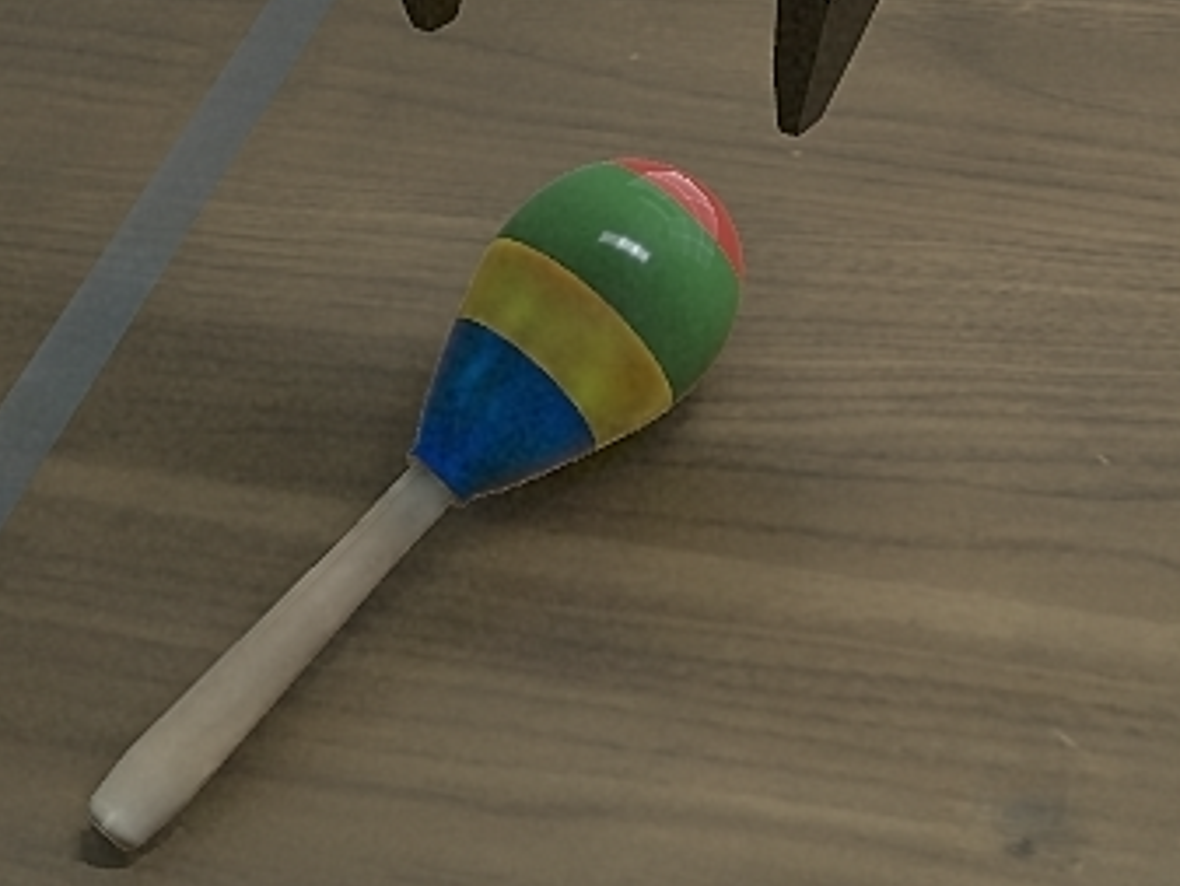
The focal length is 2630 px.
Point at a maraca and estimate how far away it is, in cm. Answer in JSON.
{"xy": [653, 302], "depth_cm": 57.6}
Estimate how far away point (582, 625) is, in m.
0.57
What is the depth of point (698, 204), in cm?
59.2
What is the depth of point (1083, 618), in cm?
54.6
